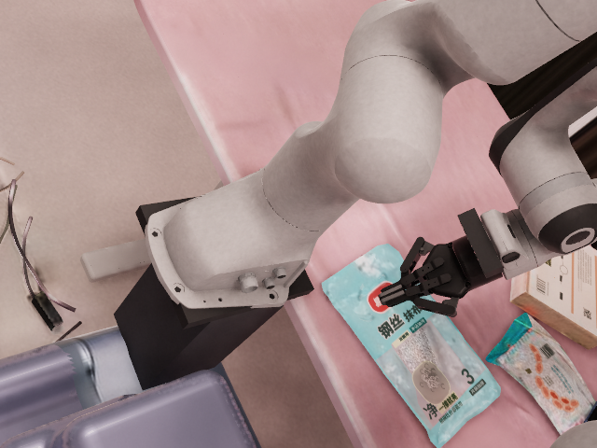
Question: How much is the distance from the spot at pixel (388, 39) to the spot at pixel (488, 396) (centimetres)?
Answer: 59.8 centimeters

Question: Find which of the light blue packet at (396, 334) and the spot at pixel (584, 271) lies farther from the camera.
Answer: the spot at pixel (584, 271)

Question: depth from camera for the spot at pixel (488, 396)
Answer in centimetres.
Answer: 110.5 centimeters

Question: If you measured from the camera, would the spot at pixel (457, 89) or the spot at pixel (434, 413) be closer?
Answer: the spot at pixel (434, 413)

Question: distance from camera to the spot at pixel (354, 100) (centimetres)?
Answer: 71.9 centimeters

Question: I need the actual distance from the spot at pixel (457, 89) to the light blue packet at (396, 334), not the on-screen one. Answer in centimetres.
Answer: 63.4 centimeters

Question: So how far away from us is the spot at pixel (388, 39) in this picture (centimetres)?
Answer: 75.0 centimeters

